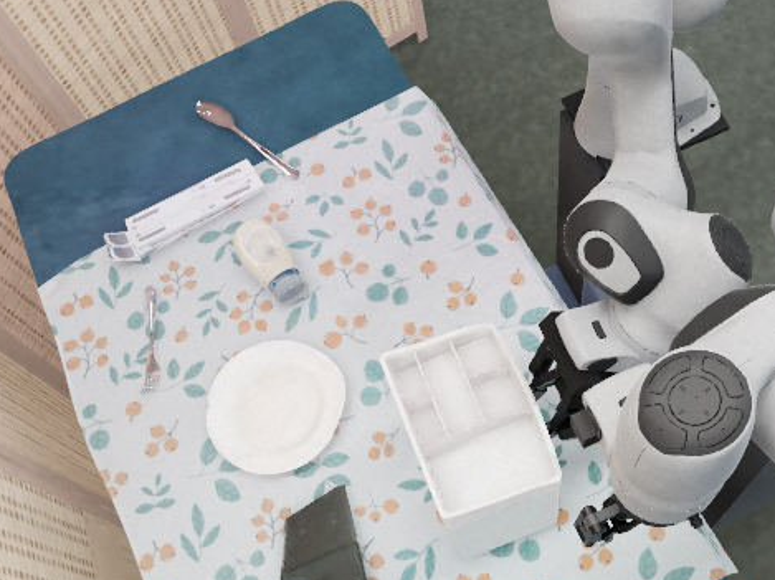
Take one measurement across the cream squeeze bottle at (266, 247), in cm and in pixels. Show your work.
True span: about 7.4 cm
Edges: (243, 265), (282, 236)
Span in the image = sqrt((282 - 243)^2 + (265 - 236)^2) = 49 px
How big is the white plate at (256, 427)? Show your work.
True span: about 20.2 cm
Edges: (206, 407), (343, 407)
Span in the image = 343 - 206 = 137 px
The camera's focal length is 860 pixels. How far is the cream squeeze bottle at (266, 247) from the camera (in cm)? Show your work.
Distance from the camera = focal length * true span / span in the image = 860 * 7.4 / 49 = 129.9 cm
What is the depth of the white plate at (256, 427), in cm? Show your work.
Distance from the camera = focal length * true span / span in the image = 860 * 20.2 / 137 = 126.8 cm
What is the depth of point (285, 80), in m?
1.462
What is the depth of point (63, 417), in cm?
177.5
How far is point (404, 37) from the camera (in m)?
2.301
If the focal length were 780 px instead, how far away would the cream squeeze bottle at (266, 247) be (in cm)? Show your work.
Distance from the camera = focal length * true span / span in the image = 780 * 7.4 / 49 = 117.8 cm
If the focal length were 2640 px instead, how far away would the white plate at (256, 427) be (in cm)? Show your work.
Distance from the camera = focal length * true span / span in the image = 2640 * 20.2 / 137 = 389.3 cm
